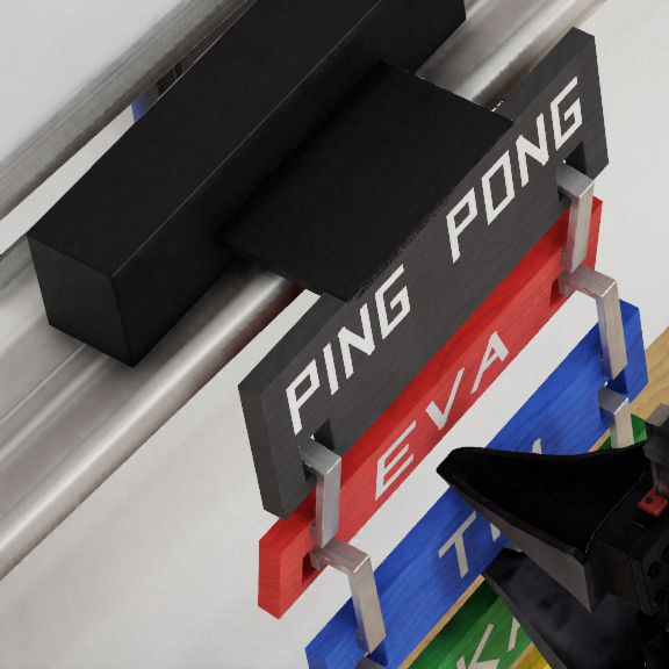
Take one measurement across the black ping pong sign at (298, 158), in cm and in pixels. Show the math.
Physical size ≈ 11.0 cm
Opposite edges: (193, 63), (470, 315)
Size in pixels = √((470 - 193)² + (315 - 63)²) = 374 px
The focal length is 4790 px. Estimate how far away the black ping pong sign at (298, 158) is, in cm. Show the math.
Distance from the camera = focal length · physical size / size in pixels = 4790 · 11.0 / 374 = 140.9 cm
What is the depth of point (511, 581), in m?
1.46
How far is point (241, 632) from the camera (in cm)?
226.8
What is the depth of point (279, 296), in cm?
135.1
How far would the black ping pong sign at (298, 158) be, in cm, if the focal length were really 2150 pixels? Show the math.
Distance from the camera = focal length · physical size / size in pixels = 2150 · 11.0 / 374 = 63.2 cm
